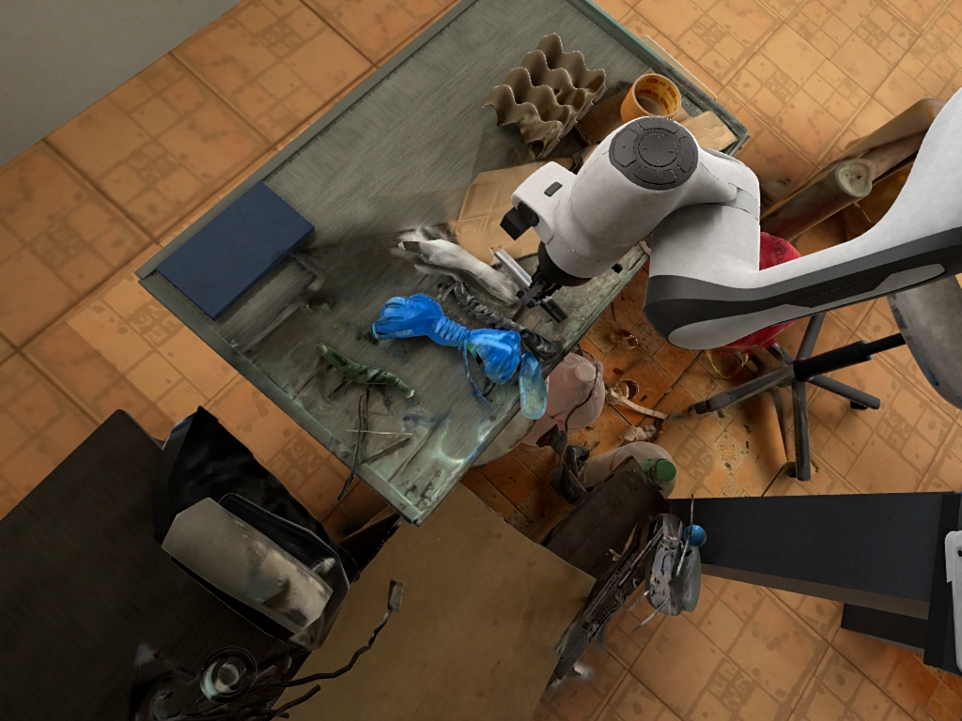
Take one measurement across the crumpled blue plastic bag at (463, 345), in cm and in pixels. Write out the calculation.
Actual size ~ 19.2 cm
Edges: (388, 299), (511, 375)
Size in the image = sqrt((511 - 388)**2 + (375 - 299)**2) = 145 px
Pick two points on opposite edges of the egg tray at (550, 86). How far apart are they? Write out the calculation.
Actual size ~ 11.7 cm
Edges: (517, 67), (577, 122)
Size in the image = sqrt((577 - 517)**2 + (122 - 67)**2) = 81 px
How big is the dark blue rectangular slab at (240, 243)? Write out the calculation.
Actual size ~ 17.9 cm
Edges: (184, 295), (286, 202)
Size in the image = sqrt((286 - 184)**2 + (295 - 202)**2) = 138 px
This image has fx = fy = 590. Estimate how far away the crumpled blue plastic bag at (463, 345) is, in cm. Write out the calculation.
Depth = focal length * actual size / size in the image = 590 * 19.2 / 145 = 78.1 cm
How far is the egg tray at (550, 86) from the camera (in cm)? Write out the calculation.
Depth = focal length * actual size / size in the image = 590 * 11.7 / 81 = 85.2 cm
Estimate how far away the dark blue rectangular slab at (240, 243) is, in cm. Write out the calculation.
Depth = focal length * actual size / size in the image = 590 * 17.9 / 138 = 76.5 cm
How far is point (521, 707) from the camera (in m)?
1.01
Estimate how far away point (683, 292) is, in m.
0.51
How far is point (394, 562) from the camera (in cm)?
87.1
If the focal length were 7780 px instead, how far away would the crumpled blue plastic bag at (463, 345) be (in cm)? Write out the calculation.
Depth = focal length * actual size / size in the image = 7780 * 19.2 / 145 = 1030.2 cm
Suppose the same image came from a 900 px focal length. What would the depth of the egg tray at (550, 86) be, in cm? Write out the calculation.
Depth = focal length * actual size / size in the image = 900 * 11.7 / 81 = 130.0 cm
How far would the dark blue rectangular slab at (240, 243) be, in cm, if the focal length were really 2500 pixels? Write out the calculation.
Depth = focal length * actual size / size in the image = 2500 * 17.9 / 138 = 324.3 cm
